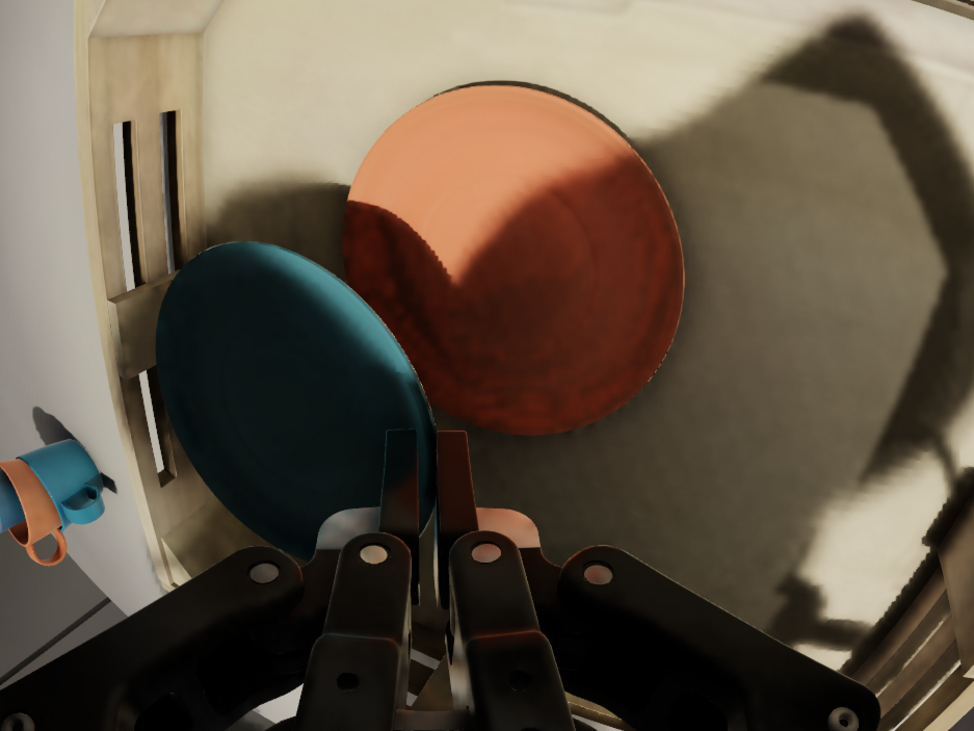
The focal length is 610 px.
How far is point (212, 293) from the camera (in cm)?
16.4
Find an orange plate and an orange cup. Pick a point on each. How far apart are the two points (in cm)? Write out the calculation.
Orange plate: pixel (571, 263), depth ≈ 15.6 cm
Orange cup: pixel (47, 512), depth ≈ 31.6 cm
Gap across the image ≈ 31.0 cm
Depth gap = 31.6 − 15.6 = 16.0 cm
Total distance = √(gap across the image² + depth gap²) = √(31.0² + 16.0²) = 34.9 cm
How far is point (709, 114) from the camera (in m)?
0.131
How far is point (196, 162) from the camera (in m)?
0.212
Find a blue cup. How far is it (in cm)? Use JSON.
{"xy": [79, 476], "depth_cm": 34.2}
